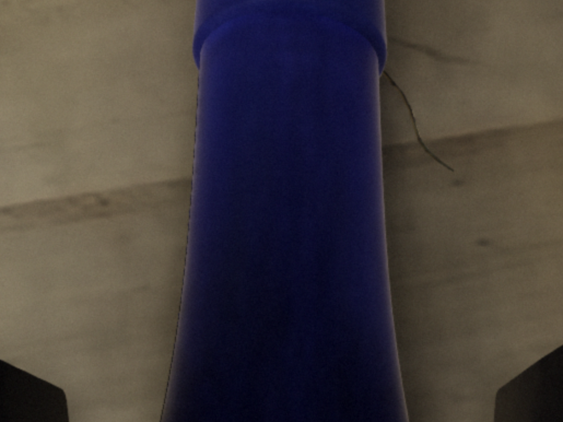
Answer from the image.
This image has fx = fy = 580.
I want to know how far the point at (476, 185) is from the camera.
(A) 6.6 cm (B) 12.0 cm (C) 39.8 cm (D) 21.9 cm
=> B
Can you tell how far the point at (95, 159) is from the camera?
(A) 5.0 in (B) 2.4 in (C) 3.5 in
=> A
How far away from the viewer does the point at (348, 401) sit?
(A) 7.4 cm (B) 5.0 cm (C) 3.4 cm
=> A
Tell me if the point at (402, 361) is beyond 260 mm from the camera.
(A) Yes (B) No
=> B
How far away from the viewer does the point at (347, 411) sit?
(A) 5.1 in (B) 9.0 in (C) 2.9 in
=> C
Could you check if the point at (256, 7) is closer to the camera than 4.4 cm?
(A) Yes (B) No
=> B
